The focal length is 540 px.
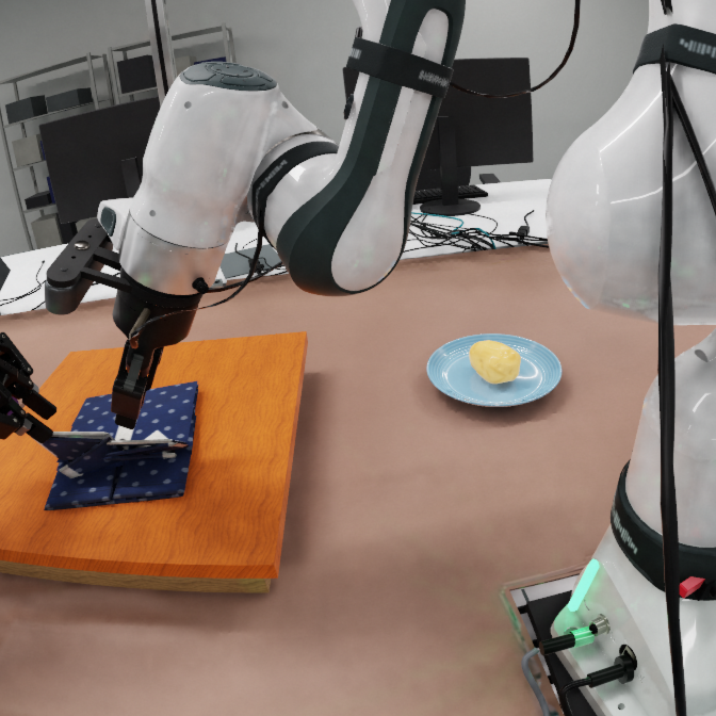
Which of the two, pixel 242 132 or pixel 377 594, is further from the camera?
pixel 377 594

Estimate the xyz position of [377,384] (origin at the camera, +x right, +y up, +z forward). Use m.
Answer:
(0.030, -0.040, 0.818)

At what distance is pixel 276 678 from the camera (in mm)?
414

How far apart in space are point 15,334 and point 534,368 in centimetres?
114.0

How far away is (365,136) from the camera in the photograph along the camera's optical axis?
0.324 m

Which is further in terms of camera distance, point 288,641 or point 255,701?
point 288,641

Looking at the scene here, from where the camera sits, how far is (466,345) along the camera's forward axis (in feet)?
2.797

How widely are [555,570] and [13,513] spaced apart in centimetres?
57.7

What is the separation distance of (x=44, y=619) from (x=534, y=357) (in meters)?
0.747

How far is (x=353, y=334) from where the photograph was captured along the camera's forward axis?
3.176ft

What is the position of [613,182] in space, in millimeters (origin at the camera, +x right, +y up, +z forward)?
(114, 75, 213)

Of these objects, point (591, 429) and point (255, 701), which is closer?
point (255, 701)

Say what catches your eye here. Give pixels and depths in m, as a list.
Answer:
- board (234, 402): 0.677 m
- polka dot cloth (95, 462): 0.542 m
- desk cables (521, 234): 1.295 m

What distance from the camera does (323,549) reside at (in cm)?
54.6

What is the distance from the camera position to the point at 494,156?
1.617m

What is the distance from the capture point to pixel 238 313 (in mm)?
1094

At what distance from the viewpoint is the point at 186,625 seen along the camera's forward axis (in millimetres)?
463

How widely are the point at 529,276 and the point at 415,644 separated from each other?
87.1 centimetres
